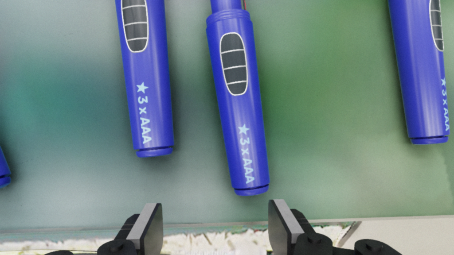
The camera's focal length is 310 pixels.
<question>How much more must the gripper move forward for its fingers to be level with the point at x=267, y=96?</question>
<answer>Roughly 14 centimetres</answer>
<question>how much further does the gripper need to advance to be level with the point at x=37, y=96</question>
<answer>Roughly 13 centimetres</answer>
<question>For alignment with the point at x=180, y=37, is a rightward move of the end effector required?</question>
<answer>No</answer>
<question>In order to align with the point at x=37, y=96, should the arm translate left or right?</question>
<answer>Left</answer>
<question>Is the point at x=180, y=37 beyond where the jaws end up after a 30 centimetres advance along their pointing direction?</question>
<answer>No</answer>
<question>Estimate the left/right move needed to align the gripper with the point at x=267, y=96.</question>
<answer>Right: 5 centimetres</answer>
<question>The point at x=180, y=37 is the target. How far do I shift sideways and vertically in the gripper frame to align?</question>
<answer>Left: 3 centimetres and up: 11 centimetres</answer>
